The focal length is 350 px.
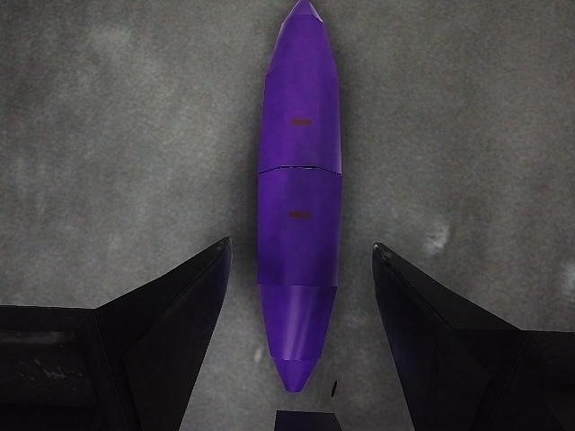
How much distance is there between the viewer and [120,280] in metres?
0.16

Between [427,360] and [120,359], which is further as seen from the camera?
[427,360]

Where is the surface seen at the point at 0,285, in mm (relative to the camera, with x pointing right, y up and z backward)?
(-133, -32, -161)

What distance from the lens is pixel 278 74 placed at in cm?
14.2

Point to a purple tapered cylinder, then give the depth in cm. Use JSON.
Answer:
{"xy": [292, 265], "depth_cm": 12.6}

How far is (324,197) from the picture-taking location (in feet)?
0.43

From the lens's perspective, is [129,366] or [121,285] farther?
[121,285]

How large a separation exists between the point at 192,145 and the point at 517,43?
168 mm

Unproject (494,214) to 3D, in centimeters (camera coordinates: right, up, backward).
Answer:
(9.6, 0.1, -16.0)

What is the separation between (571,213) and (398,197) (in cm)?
7.9

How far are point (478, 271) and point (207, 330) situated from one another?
122mm

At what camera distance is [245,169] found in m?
0.17

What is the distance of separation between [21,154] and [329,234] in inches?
6.11

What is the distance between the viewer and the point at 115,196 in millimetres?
165

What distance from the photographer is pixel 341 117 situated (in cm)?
16.8

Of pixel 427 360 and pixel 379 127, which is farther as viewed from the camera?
pixel 379 127

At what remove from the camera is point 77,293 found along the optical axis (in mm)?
159

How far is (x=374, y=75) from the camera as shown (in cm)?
17.1
